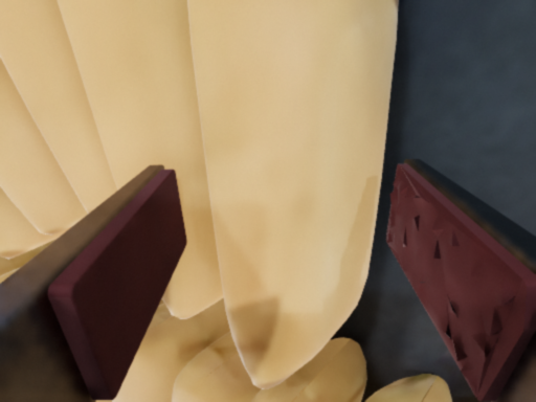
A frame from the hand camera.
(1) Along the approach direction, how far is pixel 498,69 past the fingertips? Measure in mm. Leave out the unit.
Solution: 26
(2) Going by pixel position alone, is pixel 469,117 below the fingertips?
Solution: no
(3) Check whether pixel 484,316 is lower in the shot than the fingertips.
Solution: yes
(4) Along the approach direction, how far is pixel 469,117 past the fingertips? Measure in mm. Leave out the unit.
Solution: 27
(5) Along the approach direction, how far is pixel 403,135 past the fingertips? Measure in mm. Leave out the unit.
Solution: 32
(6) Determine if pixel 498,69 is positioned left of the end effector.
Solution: no
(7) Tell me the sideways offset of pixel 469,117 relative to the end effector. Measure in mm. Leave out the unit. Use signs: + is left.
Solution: -56
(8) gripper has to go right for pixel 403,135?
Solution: yes
